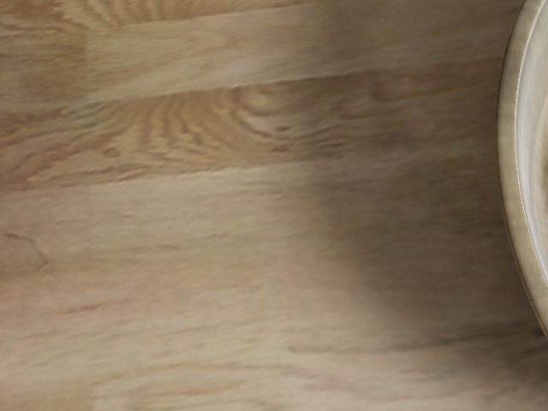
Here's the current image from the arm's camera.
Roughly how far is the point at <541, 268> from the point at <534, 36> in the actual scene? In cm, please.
9.2
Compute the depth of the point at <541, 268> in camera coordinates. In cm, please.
19.8
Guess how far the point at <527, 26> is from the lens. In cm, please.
22.1
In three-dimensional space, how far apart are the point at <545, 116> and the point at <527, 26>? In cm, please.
5.5
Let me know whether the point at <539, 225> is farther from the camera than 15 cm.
Yes.
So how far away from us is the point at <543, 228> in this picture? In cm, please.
24.6
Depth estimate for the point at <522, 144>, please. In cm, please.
22.7
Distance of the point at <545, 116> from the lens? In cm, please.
26.0
